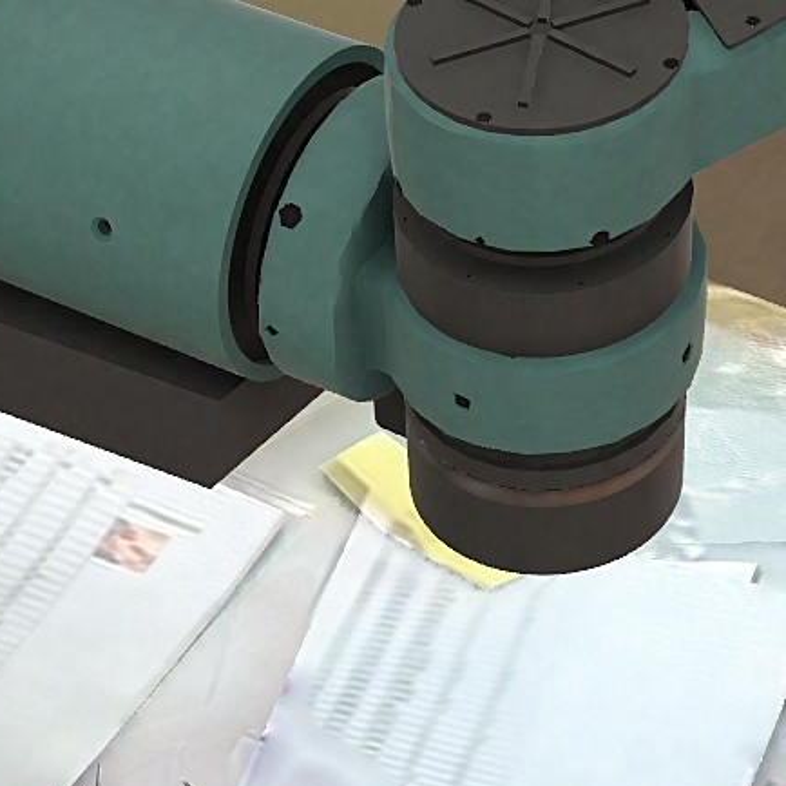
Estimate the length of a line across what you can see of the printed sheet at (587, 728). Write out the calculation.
Real span ≈ 22.1 cm
Endpoints: (282, 686), (763, 753)
Apparent span = √((763 - 282)² + (753 - 686)²) = 486 px
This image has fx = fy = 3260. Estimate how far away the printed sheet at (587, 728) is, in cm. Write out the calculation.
Distance = focal length × real span / apparent span = 3260 × 22.1 / 486 = 148.2 cm
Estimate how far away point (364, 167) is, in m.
0.82
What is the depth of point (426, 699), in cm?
150.4
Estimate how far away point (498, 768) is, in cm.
146.3
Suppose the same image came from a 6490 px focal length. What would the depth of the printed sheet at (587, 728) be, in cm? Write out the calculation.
Distance = focal length × real span / apparent span = 6490 × 22.1 / 486 = 295.1 cm
